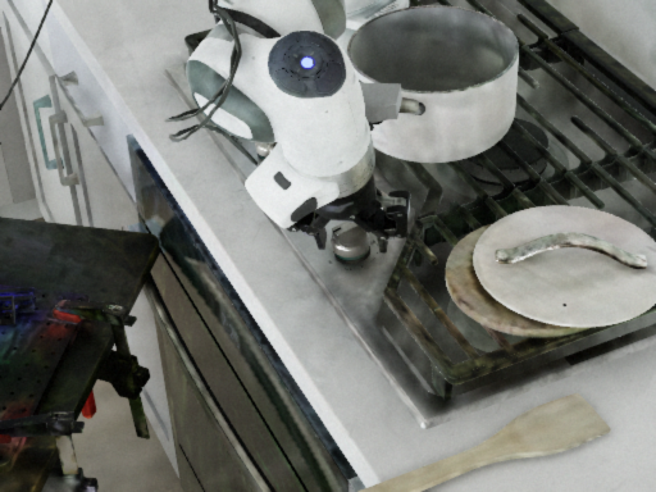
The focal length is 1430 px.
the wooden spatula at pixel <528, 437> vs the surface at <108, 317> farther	the surface at <108, 317>
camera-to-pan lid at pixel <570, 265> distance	1.48 meters
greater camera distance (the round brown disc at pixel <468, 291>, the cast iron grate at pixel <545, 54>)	the cast iron grate
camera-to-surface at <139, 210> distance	2.05 meters
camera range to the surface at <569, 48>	1.90 meters
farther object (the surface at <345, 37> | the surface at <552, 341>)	the surface at <345, 37>
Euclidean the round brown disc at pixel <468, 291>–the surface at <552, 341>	0.10 meters
